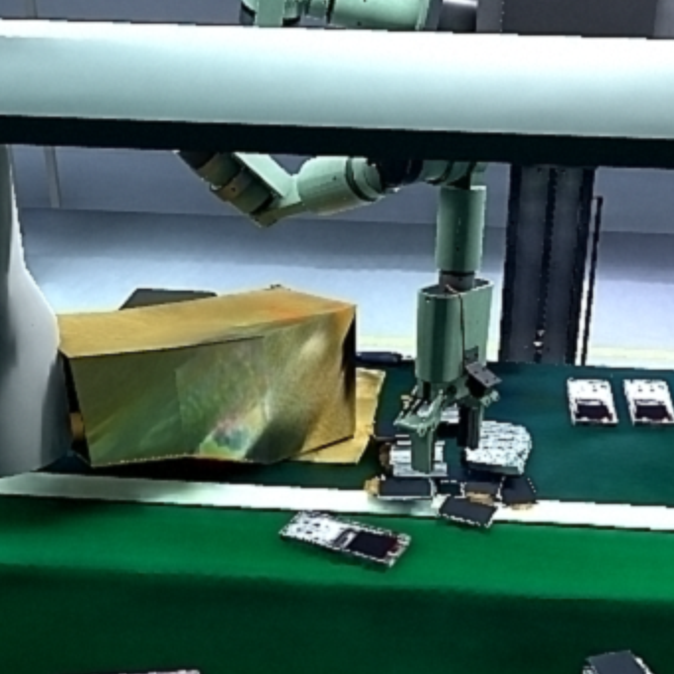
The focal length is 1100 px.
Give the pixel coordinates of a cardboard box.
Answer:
[297, 390]

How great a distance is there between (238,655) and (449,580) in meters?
0.237

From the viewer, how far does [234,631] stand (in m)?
1.026

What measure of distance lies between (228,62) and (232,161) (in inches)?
14.32

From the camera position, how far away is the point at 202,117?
2.323 feet

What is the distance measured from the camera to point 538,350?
6.448 ft

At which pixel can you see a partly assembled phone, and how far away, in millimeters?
(313,530), 1177 millimeters

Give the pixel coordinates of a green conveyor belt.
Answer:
(449, 641)

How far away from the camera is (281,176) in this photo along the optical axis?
128.7 cm

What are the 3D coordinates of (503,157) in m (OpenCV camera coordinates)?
(0.101, -0.108, 0.679)

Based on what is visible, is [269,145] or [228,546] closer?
[269,145]

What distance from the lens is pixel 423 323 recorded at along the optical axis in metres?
1.122

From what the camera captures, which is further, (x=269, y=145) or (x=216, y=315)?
(x=216, y=315)

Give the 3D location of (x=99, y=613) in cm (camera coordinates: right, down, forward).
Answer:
(-22.9, 26.8, 105.6)

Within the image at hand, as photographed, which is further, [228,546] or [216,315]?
[216,315]

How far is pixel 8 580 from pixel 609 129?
0.755 metres

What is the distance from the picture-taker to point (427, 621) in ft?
3.398

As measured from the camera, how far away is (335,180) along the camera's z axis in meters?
1.177

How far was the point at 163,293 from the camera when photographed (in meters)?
1.543

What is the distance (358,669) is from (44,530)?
0.416 metres
